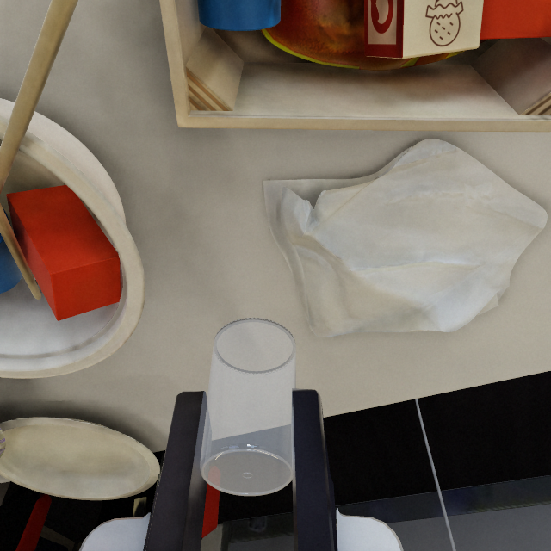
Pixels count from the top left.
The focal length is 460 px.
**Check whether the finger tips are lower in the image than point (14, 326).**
Yep.

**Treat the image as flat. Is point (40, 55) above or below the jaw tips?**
In the image, point (40, 55) is above the jaw tips.

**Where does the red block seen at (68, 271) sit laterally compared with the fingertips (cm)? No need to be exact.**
8 centimetres to the left, roughly.

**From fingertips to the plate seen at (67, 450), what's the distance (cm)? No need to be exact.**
Something like 37 centimetres.

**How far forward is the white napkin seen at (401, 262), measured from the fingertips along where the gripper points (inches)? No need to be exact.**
Around 5 inches to go.

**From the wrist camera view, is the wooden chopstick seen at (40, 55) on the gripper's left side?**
yep

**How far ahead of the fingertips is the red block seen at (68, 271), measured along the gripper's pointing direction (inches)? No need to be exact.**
It's 3 inches.

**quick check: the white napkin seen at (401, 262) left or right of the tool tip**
Right, no doubt.

